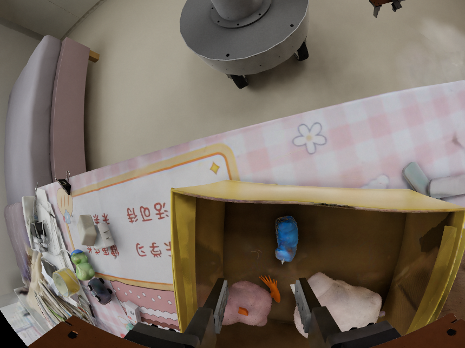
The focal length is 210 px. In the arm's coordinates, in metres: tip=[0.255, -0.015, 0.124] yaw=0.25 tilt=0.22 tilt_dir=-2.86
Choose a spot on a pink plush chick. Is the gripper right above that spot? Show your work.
Pink plush chick: at (241, 305)
Spot straight below the gripper: (280, 241)
Gap right in the image ≈ -0.037 m
Gap up in the image ≈ -0.076 m
Image right, in the arm's axes = (cos(yaw), sin(yaw)) = (cos(0.25), sin(0.25)) = (0.969, 0.247)
Image up, in the arm's axes = (-sin(yaw), cos(yaw)) = (-0.247, 0.969)
Move = gap right · image right + gap up · image up = -0.037 · (0.969, 0.247) + (-0.076) · (-0.247, 0.969) = (-0.017, -0.083) m
Goal = tip + move = (0.255, -0.015) + (-0.017, -0.083) = (0.238, -0.098) m
Distance to move = √((-0.017)² + (-0.083)²) = 0.085 m
Lined up (within 0.02 m)? 0.085 ≥ 0.02, so no
